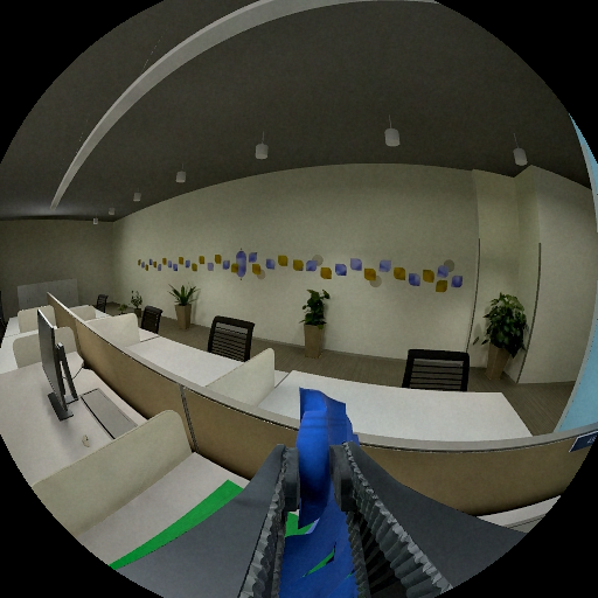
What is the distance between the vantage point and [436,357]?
3.763 feet

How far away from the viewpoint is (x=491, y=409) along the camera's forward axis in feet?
2.570

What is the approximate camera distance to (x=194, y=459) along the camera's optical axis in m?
0.544

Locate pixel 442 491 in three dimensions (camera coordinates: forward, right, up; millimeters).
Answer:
(324, 345, -464)

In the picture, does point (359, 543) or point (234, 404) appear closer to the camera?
point (359, 543)

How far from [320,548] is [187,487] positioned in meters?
0.596

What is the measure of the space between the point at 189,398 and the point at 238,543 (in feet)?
2.195

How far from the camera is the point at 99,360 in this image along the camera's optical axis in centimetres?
89.1

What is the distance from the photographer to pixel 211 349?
1.762m

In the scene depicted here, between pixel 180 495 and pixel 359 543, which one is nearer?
pixel 359 543

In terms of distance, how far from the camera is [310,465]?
0.213ft

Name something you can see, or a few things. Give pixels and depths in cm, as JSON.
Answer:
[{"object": "cream divider", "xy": [155, 437], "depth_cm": 45.6}, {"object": "black monitor", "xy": [54, 361], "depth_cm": 42.6}]

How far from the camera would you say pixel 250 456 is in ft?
1.671

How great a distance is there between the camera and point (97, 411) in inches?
24.07

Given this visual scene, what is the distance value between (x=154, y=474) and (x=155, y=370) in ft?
1.123

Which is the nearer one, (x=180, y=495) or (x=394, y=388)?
(x=180, y=495)

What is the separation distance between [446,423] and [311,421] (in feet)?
3.608

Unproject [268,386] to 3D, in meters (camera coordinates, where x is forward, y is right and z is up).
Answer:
(1.097, -0.159, -0.448)
